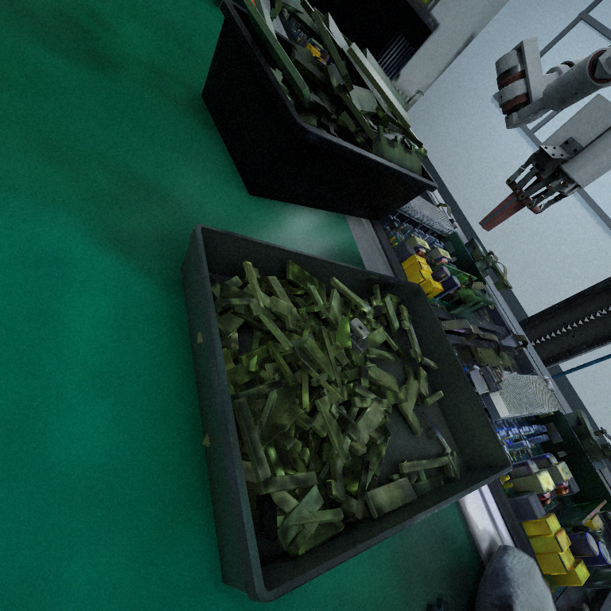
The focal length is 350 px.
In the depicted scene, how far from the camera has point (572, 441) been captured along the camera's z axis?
0.44 metres

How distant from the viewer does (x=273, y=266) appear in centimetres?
24.9

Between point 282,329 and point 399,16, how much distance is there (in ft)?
4.47

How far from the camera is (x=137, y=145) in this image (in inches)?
10.17

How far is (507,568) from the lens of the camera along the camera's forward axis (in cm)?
23.2

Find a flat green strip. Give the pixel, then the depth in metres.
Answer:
[374, 417], 0.223 metres

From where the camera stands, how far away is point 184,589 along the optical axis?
139mm

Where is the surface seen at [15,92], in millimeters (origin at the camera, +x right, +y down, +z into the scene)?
(-179, -131, 215)

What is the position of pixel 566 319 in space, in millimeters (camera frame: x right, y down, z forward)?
(704, 37, 939)

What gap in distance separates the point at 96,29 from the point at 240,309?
0.987 feet

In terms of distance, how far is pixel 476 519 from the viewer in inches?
10.70

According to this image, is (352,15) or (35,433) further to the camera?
(352,15)

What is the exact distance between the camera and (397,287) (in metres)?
0.34

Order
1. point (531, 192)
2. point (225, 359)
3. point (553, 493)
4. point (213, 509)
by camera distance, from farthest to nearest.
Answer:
point (531, 192) → point (553, 493) → point (225, 359) → point (213, 509)

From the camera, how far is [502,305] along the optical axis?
64.3 cm

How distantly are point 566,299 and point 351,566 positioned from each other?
39.20 inches

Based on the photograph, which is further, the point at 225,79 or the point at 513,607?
the point at 225,79

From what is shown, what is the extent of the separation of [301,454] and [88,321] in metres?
0.13
